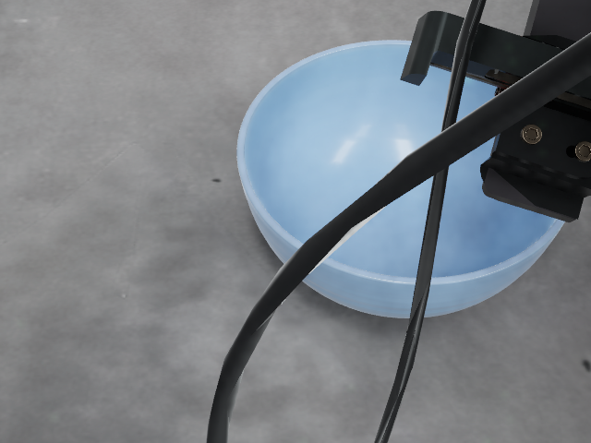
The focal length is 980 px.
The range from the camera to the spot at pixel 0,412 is 0.374 m.
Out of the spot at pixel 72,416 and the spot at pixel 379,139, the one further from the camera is the spot at pixel 379,139.
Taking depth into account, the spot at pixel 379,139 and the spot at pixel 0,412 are 0.203 m apart.
